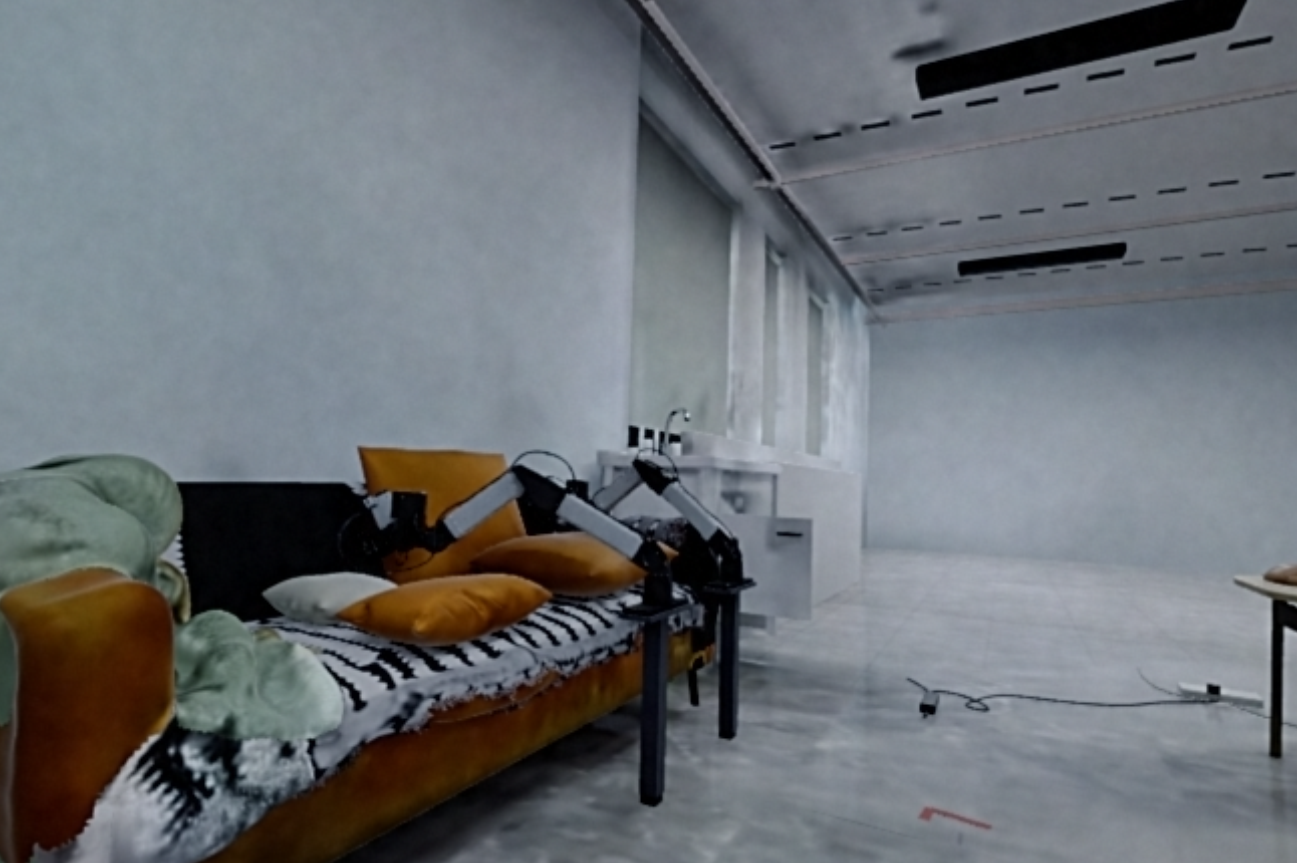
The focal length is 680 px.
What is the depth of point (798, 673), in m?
2.548
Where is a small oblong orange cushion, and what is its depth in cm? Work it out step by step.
Position in the image: (488, 605)
Edges: (347, 623), (549, 598)
Span in pixels = √((549 − 347)² + (623 − 598)²) = 204 px
Real span ≈ 38.8 cm
Depth = focal length × real span / span in pixels = 680 × 38.8 / 204 = 129.3 cm
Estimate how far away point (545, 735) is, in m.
1.387
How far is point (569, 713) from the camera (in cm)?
146.2
